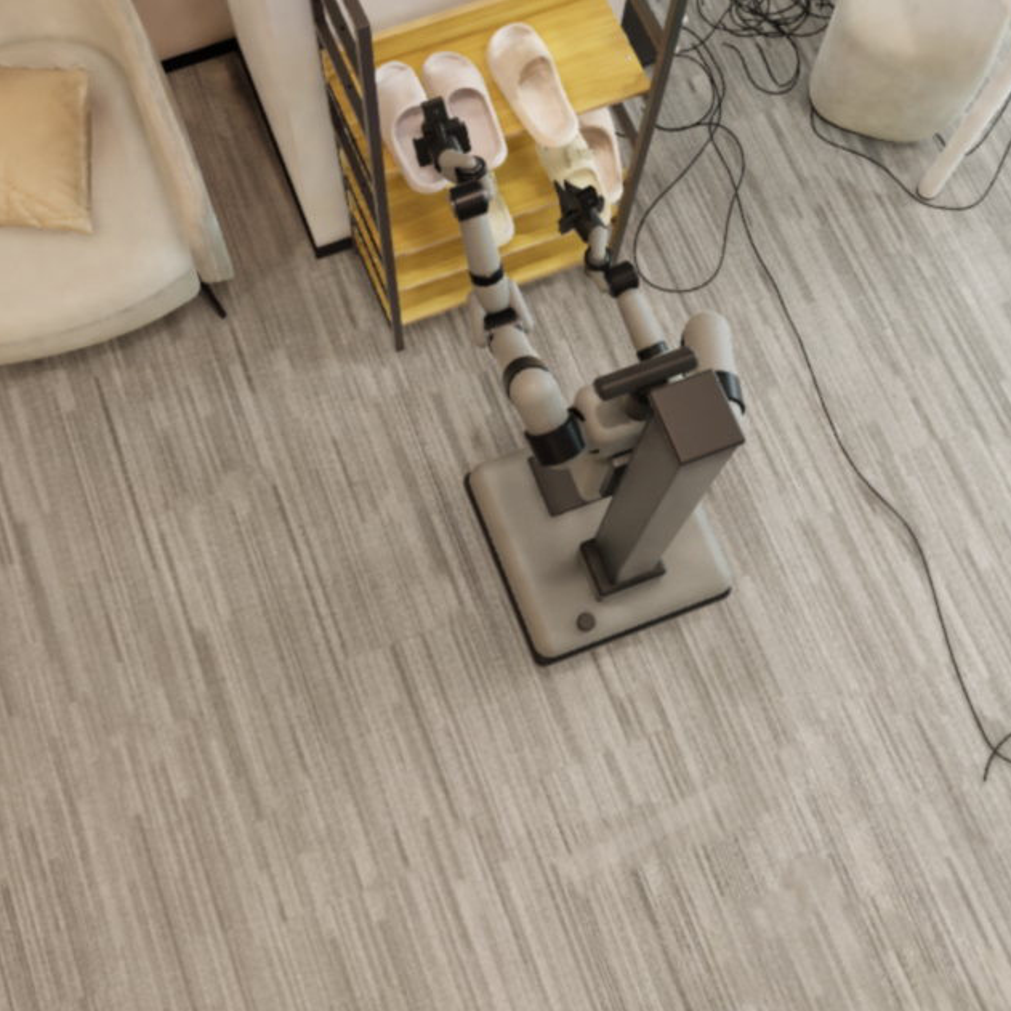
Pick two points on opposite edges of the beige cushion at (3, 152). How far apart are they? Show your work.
Actual size ≈ 36.9 cm
Endpoints: (2, 61), (4, 227)
Size in the image = √((4 - 2)² + (227 - 61)²) = 166 px
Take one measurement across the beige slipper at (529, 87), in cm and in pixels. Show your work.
Actual size ≈ 10.8 cm
Endpoints: (507, 101), (557, 72)
Size in the image = √((557 - 507)² + (101 - 72)²) = 58 px
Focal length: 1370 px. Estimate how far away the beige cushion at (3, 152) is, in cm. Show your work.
Distance = focal length × actual size / size in the image = 1370 × 36.9 / 166 = 304.5 cm
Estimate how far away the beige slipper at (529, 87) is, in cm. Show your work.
Distance = focal length × actual size / size in the image = 1370 × 10.8 / 58 = 255.1 cm
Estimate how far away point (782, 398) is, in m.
3.38
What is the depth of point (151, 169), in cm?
315.0
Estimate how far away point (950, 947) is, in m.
2.99
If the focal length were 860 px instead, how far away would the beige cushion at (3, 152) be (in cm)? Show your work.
Distance = focal length × actual size / size in the image = 860 × 36.9 / 166 = 191.2 cm
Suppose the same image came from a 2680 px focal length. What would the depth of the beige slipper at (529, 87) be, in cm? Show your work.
Distance = focal length × actual size / size in the image = 2680 × 10.8 / 58 = 499.0 cm
